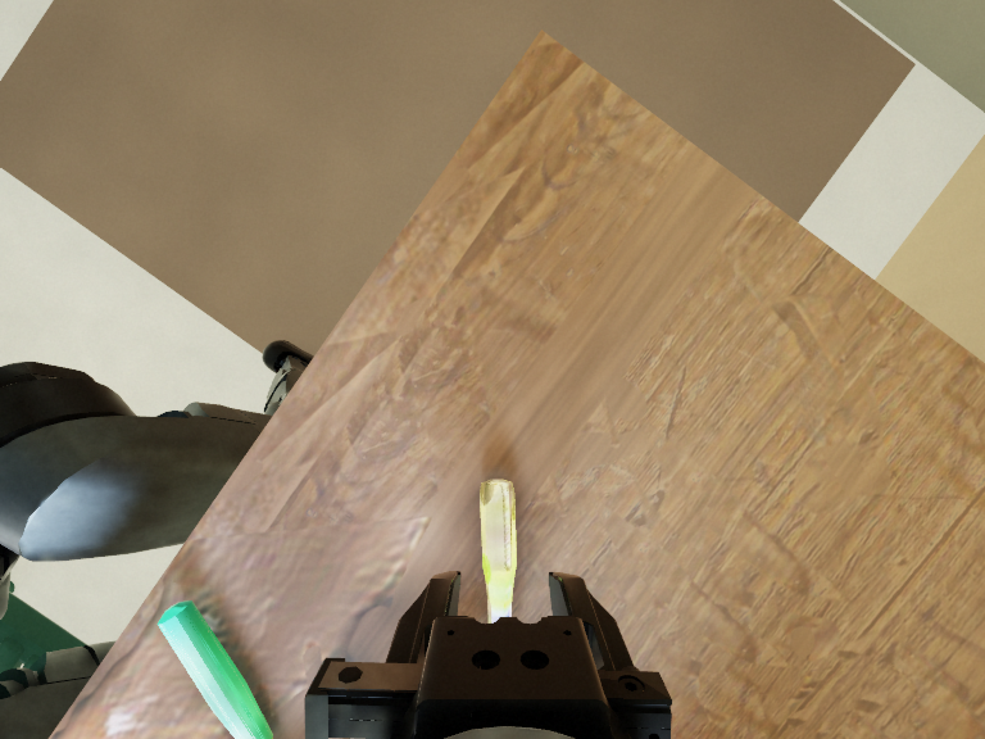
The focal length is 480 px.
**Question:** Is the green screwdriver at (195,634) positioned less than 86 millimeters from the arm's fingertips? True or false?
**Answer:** false

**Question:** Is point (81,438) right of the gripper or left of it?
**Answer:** left

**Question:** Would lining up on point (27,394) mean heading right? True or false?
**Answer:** false

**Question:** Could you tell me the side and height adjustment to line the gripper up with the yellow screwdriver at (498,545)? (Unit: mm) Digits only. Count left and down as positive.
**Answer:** [1, -8]

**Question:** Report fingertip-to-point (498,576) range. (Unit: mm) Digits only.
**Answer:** 8

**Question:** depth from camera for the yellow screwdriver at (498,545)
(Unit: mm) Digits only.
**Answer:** 202

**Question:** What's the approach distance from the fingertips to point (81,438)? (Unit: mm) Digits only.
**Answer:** 90

